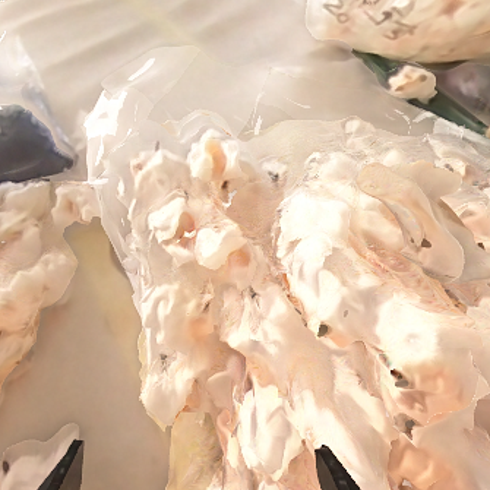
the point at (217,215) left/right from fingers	11 mm right
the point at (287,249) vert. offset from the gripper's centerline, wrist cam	14 mm up
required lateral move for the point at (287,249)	right
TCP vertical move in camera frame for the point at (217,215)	up
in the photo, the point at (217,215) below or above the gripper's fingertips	above
